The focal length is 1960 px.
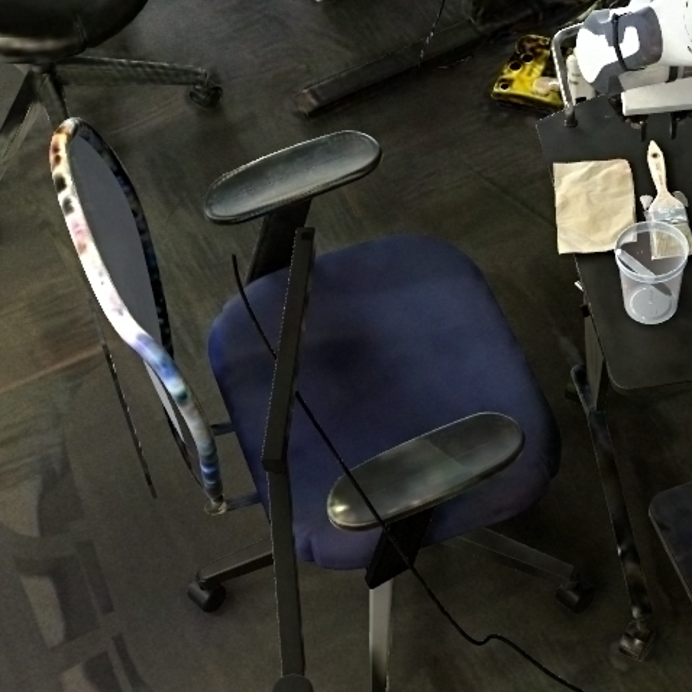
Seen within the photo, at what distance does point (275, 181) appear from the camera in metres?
2.883

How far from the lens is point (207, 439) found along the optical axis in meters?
2.387

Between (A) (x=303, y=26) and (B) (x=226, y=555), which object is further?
(A) (x=303, y=26)

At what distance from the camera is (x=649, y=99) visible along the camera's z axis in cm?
239.3

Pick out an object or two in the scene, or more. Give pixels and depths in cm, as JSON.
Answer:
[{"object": "clear cup", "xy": [642, 238], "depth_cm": 249.5}, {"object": "paint brush", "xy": [663, 212], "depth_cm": 261.4}]

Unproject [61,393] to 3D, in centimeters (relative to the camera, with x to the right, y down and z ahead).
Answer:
(-50.4, 8.3, 347.1)

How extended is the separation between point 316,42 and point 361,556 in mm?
1557

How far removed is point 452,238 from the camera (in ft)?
11.779

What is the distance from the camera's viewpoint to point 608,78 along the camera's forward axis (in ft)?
7.423

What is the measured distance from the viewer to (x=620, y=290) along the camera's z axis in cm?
255.8

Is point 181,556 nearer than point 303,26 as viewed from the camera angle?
Yes

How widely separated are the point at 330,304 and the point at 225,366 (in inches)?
7.25

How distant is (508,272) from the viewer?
3.525 m

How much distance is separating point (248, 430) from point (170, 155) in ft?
3.712

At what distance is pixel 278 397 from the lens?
1.880 m

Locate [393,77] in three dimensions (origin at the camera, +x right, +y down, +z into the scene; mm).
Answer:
(92, -524, 3819)

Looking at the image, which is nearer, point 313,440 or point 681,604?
point 313,440

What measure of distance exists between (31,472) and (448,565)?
0.750 m
